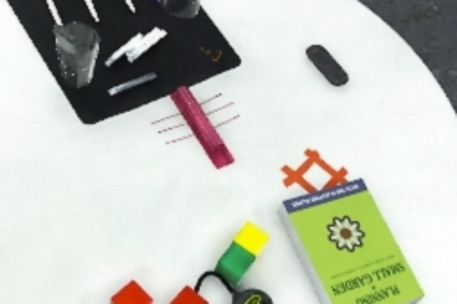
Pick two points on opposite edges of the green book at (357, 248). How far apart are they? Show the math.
Physical span ≈ 18.4 cm
Edges: (306, 273), (392, 232)
Span in the image = √((392 - 306)² + (273 - 232)²) = 95 px
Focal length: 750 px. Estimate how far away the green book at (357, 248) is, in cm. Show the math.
Depth = focal length × physical span / span in the image = 750 × 18.4 / 95 = 145.3 cm
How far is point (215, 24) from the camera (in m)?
1.651
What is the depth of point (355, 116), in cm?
160.3
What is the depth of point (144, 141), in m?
1.447
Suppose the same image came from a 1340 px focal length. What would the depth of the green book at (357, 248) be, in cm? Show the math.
Depth = focal length × physical span / span in the image = 1340 × 18.4 / 95 = 259.5 cm
